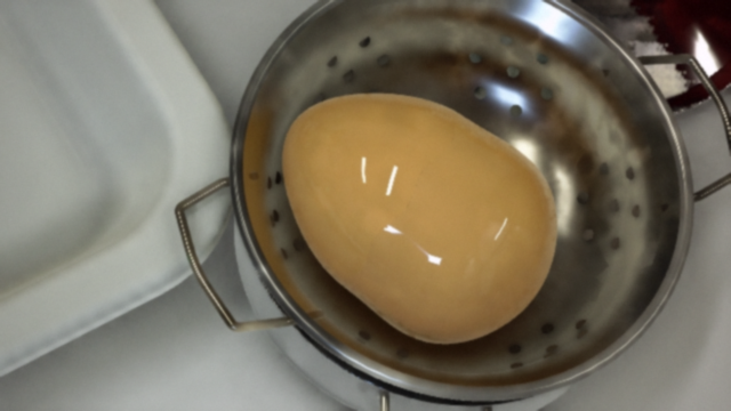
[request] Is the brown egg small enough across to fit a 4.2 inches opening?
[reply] Yes
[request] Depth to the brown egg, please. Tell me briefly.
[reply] The brown egg sits 20.6 inches from the camera.
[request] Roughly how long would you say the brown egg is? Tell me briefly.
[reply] The object referred to as the brown egg is roughly 2.5 inches long.
